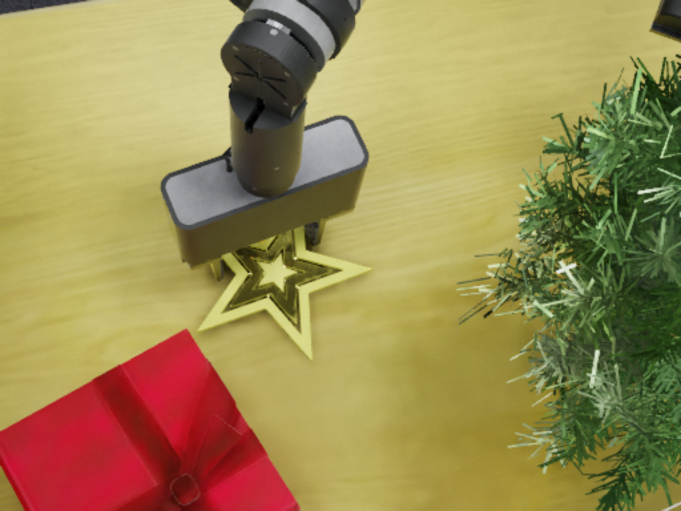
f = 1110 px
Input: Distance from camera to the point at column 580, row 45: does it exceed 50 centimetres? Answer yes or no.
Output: Yes
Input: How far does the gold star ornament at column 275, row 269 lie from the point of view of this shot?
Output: 91.3 centimetres
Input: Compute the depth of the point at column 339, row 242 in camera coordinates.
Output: 93.4 centimetres
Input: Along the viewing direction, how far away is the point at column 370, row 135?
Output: 97.9 centimetres
